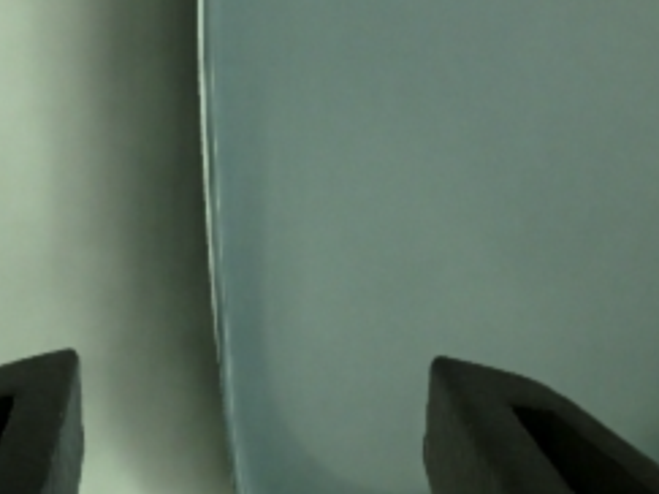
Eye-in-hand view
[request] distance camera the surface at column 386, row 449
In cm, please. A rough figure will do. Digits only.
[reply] 16
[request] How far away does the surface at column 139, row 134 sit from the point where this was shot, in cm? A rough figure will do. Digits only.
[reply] 13
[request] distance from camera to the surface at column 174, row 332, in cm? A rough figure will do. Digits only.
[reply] 14
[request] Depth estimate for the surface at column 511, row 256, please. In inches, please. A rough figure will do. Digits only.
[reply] 6
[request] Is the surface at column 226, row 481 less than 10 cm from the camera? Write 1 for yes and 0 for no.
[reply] 0
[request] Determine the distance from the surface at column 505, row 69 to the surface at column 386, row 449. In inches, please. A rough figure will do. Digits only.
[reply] 2
